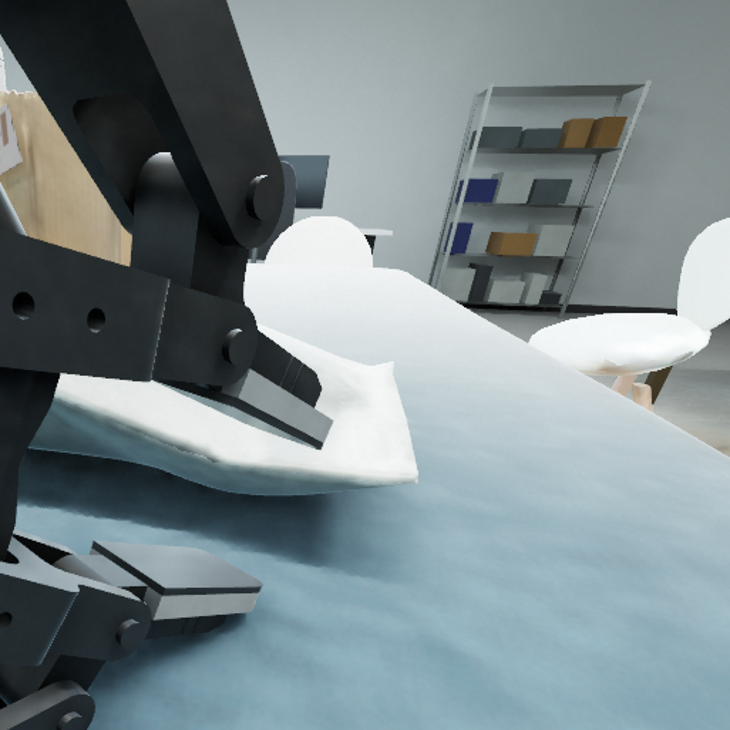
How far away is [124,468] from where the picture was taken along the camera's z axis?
0.187 meters

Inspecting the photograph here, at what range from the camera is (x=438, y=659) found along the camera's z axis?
11.9 centimetres

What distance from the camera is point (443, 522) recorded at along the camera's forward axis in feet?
0.613

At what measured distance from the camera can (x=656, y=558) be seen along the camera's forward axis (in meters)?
0.187

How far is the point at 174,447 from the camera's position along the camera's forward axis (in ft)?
0.503

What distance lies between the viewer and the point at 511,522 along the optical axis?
19.5 cm

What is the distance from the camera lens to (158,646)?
0.329 feet

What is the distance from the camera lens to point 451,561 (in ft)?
0.536

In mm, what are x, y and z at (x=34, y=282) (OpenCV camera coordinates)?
(-32, -8, 52)

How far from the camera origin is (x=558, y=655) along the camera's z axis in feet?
0.427
